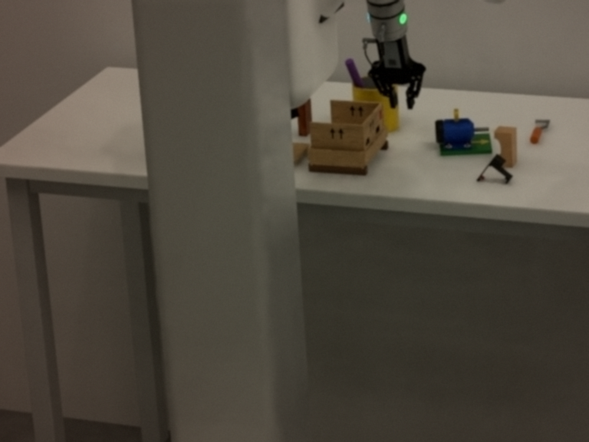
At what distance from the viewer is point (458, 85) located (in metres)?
4.148

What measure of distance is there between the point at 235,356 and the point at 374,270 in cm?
101.9

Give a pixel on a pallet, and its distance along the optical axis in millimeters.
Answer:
(327, 160), 3800 millimeters

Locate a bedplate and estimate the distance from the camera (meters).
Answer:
(482, 140), 3.885 meters

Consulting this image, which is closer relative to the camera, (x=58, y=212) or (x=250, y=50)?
(x=250, y=50)

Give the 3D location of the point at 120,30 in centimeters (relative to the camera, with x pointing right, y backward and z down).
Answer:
(-31.8, -435.3, -34.8)

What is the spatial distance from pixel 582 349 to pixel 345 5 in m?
0.744

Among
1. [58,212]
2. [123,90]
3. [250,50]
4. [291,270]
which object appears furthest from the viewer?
[58,212]

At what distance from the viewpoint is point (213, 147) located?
3.245 meters

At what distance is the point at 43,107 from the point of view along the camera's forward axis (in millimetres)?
4476

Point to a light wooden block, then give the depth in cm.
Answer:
(509, 145), 376.9 cm

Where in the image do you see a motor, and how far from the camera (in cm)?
(458, 128), 385.3 cm

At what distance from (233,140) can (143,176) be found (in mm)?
645

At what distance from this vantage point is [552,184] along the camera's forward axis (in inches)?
146.04

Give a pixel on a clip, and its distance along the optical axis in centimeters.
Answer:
(498, 163), 371.0 centimeters

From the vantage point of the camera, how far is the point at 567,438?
14.226 ft

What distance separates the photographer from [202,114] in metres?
3.231

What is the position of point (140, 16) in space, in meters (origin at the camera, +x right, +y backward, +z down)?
(-0.207, -3.204, -0.275)

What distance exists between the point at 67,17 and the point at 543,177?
3.532 ft

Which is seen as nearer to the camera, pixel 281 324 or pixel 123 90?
pixel 281 324

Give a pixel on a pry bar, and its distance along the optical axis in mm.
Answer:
(360, 84), 3954 mm

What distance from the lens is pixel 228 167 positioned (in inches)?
127.92

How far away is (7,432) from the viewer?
468.9 cm
